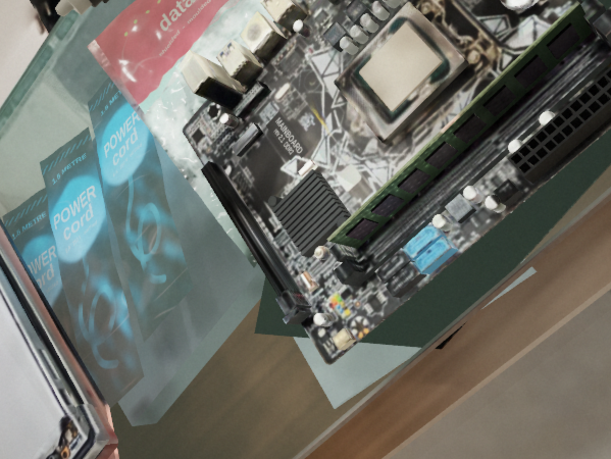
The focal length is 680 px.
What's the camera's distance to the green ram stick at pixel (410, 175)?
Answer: approx. 28.2 centimetres
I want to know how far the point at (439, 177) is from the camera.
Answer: approx. 29.6 centimetres
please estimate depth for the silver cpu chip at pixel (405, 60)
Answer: approx. 31.2 centimetres
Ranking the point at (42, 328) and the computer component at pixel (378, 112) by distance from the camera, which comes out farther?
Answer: the point at (42, 328)
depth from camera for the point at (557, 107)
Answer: approx. 27.7 centimetres
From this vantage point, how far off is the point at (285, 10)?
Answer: approx. 34.5 centimetres
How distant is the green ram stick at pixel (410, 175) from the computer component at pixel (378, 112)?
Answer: approx. 4.9 centimetres
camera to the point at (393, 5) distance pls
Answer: approx. 32.5 centimetres
